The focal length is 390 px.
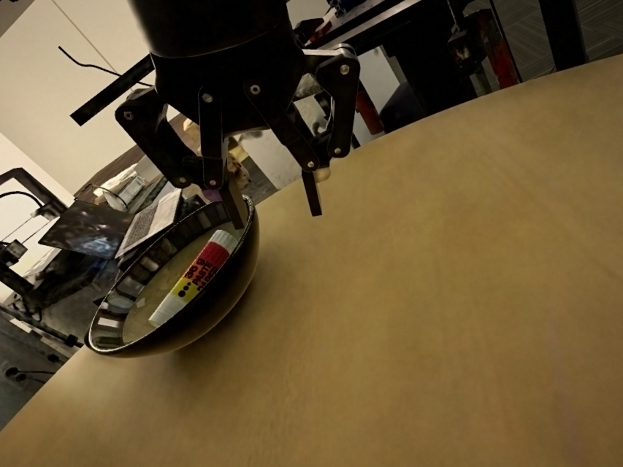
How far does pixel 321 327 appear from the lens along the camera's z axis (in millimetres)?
285

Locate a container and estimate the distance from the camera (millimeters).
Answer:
(109,197), 1818 millimeters

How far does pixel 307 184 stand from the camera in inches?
9.93

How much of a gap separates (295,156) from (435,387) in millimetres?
152

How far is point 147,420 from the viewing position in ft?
1.055

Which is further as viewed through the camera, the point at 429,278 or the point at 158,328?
the point at 158,328

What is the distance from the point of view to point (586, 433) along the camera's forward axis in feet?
0.507

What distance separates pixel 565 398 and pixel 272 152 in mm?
1956

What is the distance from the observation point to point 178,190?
155.3cm

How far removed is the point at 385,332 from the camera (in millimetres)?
248

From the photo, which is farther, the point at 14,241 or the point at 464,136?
the point at 14,241

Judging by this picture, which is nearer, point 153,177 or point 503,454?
point 503,454

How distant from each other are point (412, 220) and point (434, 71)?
32.9 centimetres

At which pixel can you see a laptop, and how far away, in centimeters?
[96,239], 139.0 centimeters

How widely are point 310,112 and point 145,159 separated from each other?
2.903ft

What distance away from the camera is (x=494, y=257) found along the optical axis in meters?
0.242

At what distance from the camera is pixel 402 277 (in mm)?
275

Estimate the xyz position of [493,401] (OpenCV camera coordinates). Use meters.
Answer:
(0.086, 0.080, 0.183)

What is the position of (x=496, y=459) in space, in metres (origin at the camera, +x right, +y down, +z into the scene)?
(0.080, 0.097, 0.166)
